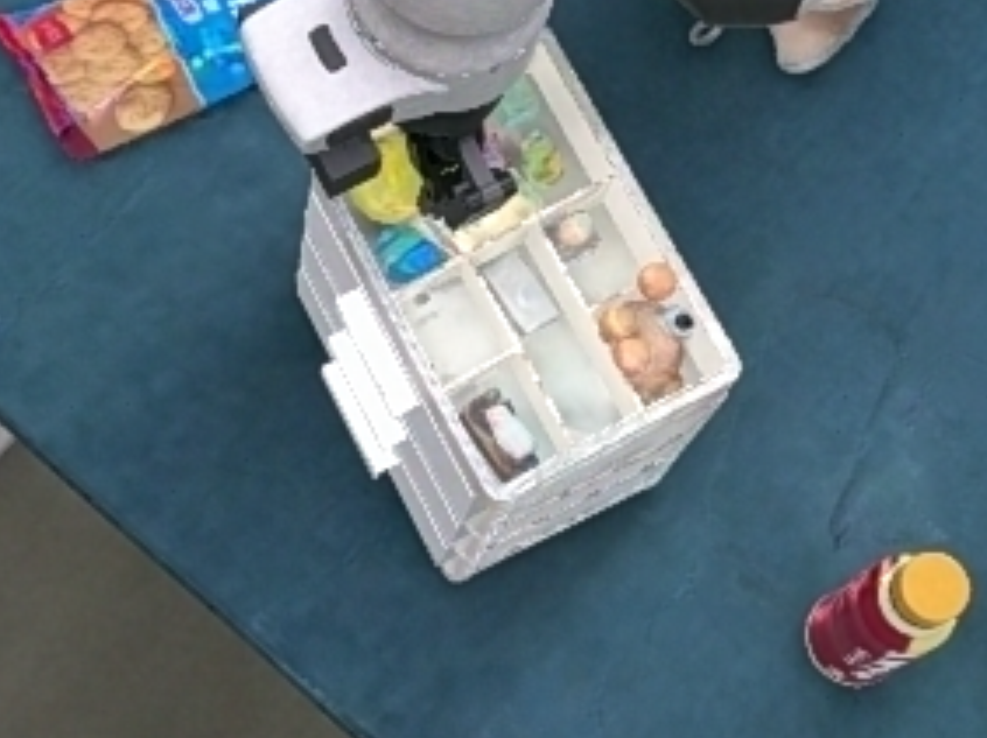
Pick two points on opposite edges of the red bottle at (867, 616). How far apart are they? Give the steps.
Real span ≈ 4.9 cm
Edges: (847, 586), (899, 664)
Span in pixels = sqrt((899 - 847)^2 + (664 - 586)^2) = 94 px
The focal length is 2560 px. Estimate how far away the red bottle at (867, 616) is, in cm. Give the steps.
Distance = focal length * real span / span in pixels = 2560 * 4.9 / 94 = 133.4 cm
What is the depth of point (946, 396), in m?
1.53
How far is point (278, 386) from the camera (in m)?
1.51
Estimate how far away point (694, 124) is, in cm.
157.4
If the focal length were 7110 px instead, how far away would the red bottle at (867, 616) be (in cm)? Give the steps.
Distance = focal length * real span / span in pixels = 7110 * 4.9 / 94 = 370.6 cm
